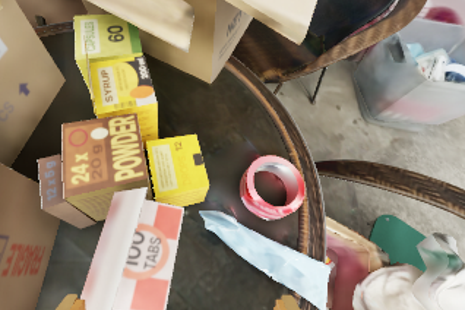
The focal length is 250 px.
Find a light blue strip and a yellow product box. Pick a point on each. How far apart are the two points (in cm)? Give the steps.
Light blue strip: pixel (306, 274), depth ≈ 38.3 cm
Yellow product box: pixel (173, 182), depth ≈ 36.8 cm
Offset in the image plane ≈ 24.5 cm
Depth offset = 38.3 − 36.8 = 1.5 cm
Distance = √(offset in the image plane² + depth offset²) = √(24.5² + 1.5²) = 24.5 cm
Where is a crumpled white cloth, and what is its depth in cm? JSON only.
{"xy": [392, 294], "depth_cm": 53.5}
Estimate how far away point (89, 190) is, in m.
0.281
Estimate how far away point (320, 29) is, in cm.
120.3
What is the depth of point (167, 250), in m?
0.230
